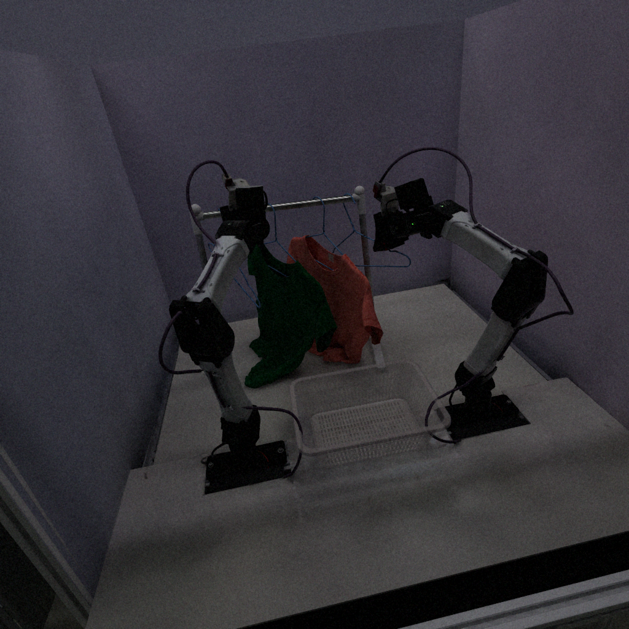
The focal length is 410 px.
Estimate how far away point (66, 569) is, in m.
0.721
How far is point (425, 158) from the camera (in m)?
1.531
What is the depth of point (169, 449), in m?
1.104
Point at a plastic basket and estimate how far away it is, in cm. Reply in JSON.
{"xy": [306, 395], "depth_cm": 112.3}
